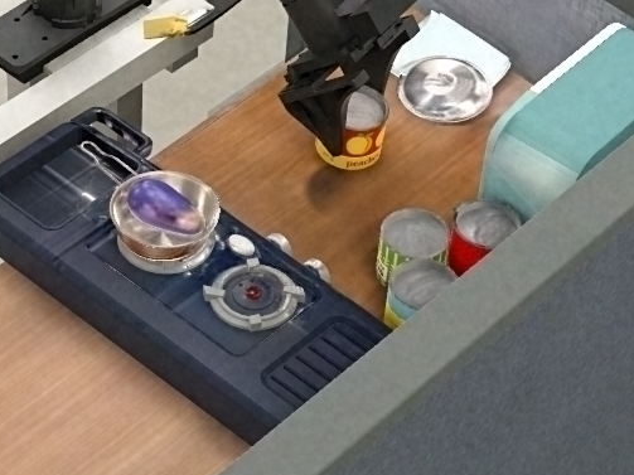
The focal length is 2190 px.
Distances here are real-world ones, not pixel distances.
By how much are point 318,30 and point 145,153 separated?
198 millimetres

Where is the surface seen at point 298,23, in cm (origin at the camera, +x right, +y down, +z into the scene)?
(-1.8, -19.8, 202.9)

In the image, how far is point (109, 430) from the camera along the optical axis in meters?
1.864

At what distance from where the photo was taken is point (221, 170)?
82.51 inches

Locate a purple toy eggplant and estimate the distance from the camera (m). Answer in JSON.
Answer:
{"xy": [177, 212], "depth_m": 1.935}

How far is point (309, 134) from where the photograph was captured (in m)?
2.141

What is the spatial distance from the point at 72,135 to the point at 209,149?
0.447ft

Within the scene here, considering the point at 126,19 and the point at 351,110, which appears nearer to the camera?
the point at 351,110

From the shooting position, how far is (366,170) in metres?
2.110

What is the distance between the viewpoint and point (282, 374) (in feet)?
6.123

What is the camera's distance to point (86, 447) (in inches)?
72.78

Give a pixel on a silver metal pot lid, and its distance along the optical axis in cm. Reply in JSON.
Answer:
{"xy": [439, 87], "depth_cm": 218.5}

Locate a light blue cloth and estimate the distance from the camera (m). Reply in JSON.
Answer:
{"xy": [451, 42], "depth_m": 2.237}

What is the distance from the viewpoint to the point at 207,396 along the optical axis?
186.7 centimetres

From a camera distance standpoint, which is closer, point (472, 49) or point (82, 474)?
point (82, 474)

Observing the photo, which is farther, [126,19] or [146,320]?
[126,19]

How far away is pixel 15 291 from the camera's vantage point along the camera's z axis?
6.455 feet

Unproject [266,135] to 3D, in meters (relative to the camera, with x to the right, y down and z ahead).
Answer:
(-0.049, -0.099, 2.135)

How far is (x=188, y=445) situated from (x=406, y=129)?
1.493 ft

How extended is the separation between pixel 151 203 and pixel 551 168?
353 mm
